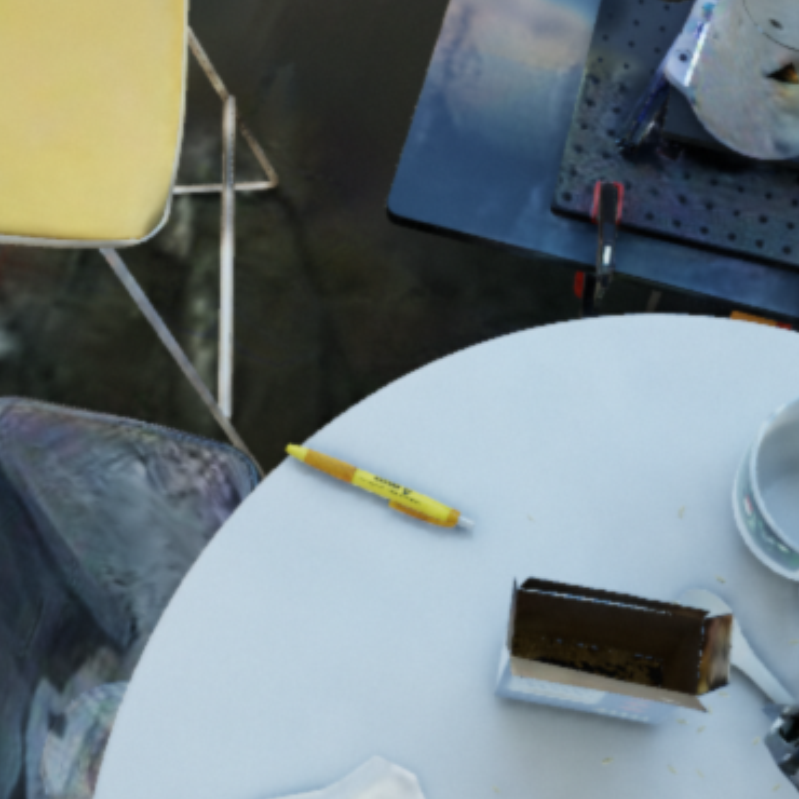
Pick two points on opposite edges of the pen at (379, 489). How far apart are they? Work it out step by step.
Real span ≈ 13.8 cm
Edges: (285, 449), (471, 529)
Apparent span = √((471 - 285)² + (529 - 449)²) = 202 px
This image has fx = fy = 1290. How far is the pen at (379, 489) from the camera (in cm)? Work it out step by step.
Distance = focal length × real span / apparent span = 1290 × 13.8 / 202 = 88.1 cm
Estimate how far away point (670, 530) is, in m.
0.895
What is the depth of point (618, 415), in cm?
92.3
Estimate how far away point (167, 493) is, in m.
1.287
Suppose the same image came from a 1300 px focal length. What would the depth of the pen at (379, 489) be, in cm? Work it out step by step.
Distance = focal length × real span / apparent span = 1300 × 13.8 / 202 = 88.8 cm
